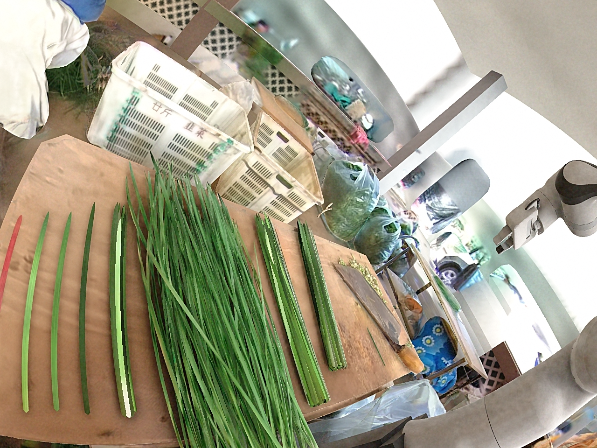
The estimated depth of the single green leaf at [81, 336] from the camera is 6.9 in.
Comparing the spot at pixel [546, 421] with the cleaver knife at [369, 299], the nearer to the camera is the spot at pixel [546, 421].
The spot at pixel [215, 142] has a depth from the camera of 42.0 in.
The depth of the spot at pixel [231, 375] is 8.5 in.
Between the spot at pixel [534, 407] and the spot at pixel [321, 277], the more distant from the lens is the spot at pixel [321, 277].
